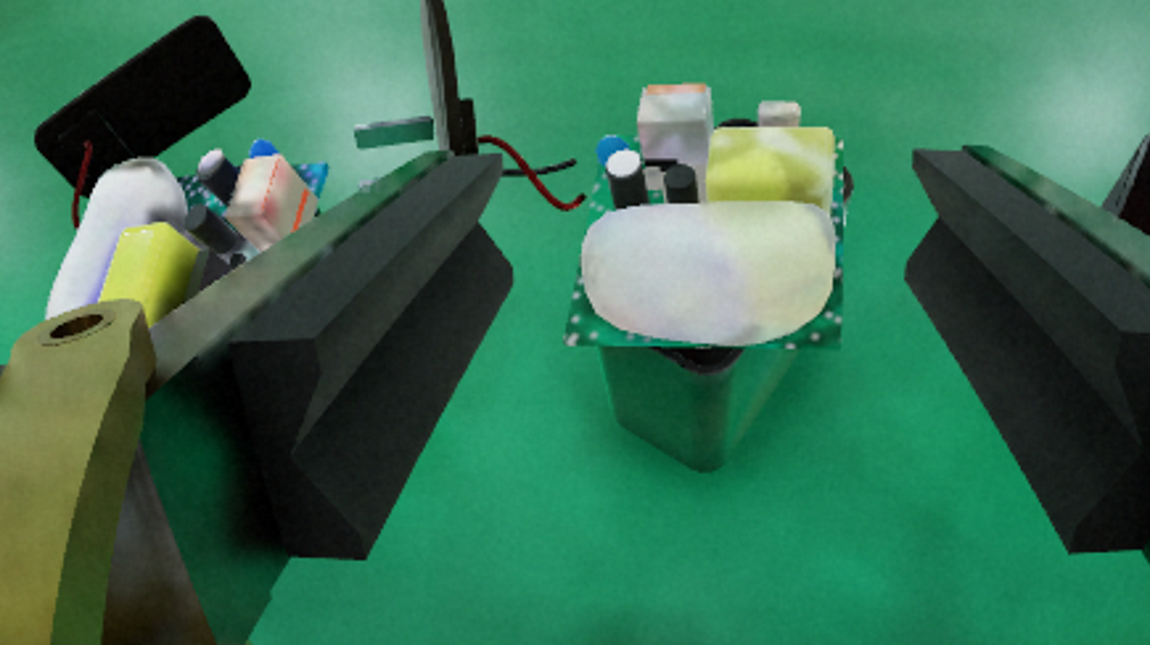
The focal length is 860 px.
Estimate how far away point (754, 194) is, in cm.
13.4
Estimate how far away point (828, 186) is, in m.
0.131
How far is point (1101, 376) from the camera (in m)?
0.064
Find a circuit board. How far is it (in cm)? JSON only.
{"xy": [680, 257], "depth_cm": 12.7}
